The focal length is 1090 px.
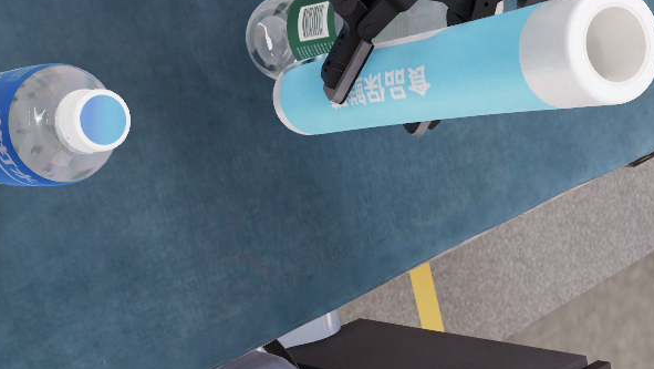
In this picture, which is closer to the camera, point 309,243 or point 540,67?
point 540,67

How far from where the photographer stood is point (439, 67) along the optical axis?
0.493 m

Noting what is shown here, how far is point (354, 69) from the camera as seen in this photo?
22.19 inches

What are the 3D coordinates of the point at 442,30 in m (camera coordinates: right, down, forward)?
(0.054, -0.072, 0.511)

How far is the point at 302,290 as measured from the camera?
33.31 inches

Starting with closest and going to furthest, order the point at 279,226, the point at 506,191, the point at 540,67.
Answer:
the point at 540,67, the point at 279,226, the point at 506,191

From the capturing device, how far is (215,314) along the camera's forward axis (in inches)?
31.45

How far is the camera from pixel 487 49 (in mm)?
457

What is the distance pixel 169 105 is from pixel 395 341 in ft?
1.728

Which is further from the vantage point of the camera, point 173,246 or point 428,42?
point 173,246

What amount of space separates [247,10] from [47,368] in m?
0.297

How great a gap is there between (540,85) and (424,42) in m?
0.096

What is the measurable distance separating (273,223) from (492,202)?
0.236 meters

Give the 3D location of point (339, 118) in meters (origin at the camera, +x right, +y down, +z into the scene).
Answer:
(0.007, -0.037, 0.606)

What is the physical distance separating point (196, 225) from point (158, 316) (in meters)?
0.071

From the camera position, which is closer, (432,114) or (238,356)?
(432,114)

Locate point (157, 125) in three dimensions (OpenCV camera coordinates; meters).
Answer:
(-0.120, -0.042, 0.770)

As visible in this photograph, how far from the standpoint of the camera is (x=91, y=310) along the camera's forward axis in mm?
740

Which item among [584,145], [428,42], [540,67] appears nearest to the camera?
[540,67]

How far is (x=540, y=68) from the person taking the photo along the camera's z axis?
0.425 meters

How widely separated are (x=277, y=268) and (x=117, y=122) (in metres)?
0.330

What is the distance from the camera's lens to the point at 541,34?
0.422m

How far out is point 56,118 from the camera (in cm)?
52.2
